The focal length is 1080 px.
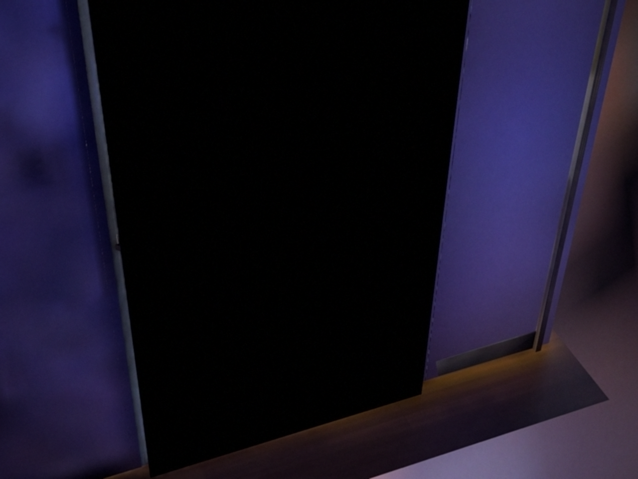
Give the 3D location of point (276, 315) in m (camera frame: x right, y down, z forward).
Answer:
(-0.120, 0.215, 3.058)

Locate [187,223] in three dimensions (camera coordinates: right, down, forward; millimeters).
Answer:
(-332, -40, 2722)

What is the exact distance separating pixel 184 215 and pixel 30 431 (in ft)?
2.75

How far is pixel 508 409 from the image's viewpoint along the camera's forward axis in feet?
11.56

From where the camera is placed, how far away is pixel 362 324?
322.7 cm

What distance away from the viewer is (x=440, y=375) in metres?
3.63

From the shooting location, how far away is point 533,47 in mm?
2878

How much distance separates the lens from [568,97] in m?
3.05

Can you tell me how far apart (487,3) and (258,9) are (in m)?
0.65

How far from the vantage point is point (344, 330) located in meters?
3.21

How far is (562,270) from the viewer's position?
139.04 inches

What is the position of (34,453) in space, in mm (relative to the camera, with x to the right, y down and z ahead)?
(-820, 616, 3096)

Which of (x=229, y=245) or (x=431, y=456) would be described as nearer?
(x=229, y=245)

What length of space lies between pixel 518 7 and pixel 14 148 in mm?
1310

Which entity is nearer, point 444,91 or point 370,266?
point 444,91

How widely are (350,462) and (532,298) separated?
2.668 ft

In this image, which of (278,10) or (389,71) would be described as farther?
(389,71)

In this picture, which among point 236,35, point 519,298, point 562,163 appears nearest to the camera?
point 236,35

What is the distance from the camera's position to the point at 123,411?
3133mm

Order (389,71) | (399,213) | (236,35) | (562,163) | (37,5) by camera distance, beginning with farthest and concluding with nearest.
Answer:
(562,163) > (399,213) > (389,71) > (236,35) > (37,5)

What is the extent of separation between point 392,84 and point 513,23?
1.241 feet

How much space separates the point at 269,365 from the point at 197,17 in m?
1.19

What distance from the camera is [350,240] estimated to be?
9.798 ft
